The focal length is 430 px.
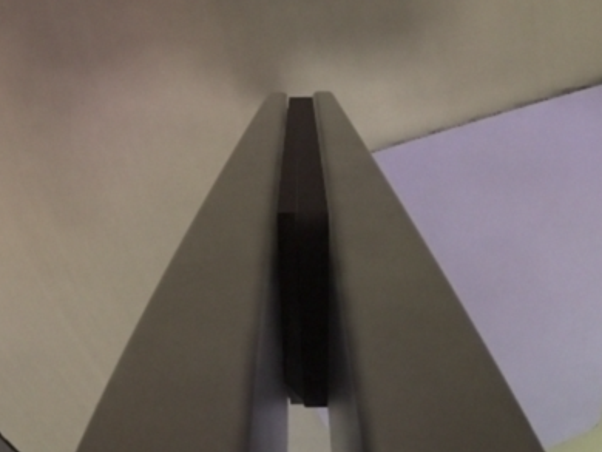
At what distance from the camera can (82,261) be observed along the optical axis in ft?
0.61

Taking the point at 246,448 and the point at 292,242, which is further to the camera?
the point at 292,242

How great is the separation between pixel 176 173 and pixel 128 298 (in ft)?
0.24

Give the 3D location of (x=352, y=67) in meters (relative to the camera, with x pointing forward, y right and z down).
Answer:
(0.146, 0.018, -0.057)

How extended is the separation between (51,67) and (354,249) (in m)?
0.17

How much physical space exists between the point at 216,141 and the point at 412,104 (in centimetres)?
7.6

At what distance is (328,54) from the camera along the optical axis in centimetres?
14.3

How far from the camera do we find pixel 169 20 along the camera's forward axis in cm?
13.6

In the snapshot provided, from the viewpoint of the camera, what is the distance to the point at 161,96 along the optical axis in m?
0.15

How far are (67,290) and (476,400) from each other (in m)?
0.22

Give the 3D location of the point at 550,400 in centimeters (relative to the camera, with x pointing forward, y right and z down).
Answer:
(24.3, 16.6, 12.5)

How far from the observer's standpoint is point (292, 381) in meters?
0.04

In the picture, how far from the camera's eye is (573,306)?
0.663 ft

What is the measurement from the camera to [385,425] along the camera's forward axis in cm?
1.8

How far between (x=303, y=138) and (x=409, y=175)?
114mm

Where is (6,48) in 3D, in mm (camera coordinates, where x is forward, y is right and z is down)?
(138, -124, -68)

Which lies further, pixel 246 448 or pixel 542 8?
pixel 542 8

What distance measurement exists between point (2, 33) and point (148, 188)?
3.68 inches

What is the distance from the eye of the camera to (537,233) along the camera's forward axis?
0.18 metres

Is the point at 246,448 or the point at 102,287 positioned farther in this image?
the point at 102,287

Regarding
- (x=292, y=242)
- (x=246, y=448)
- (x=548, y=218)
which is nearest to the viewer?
(x=246, y=448)

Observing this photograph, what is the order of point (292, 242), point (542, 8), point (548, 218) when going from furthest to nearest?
point (548, 218) → point (542, 8) → point (292, 242)

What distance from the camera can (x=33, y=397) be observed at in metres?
0.24
